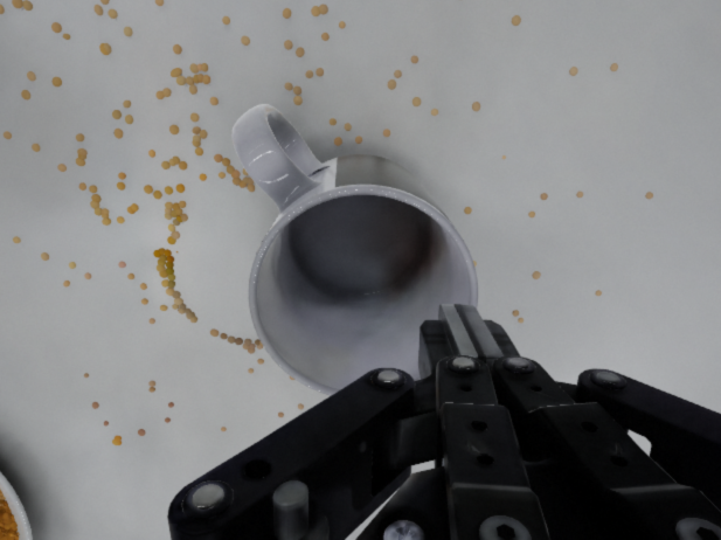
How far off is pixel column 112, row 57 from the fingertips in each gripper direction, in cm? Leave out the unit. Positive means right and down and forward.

[-15, -9, 13]

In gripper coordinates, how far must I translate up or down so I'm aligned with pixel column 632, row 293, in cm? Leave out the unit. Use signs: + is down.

4

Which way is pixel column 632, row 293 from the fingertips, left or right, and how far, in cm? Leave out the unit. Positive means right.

13

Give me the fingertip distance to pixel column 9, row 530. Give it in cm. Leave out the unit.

35

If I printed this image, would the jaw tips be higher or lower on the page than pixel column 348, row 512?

higher

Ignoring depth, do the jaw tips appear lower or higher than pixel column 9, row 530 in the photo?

higher

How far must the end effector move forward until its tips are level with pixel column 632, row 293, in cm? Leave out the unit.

13

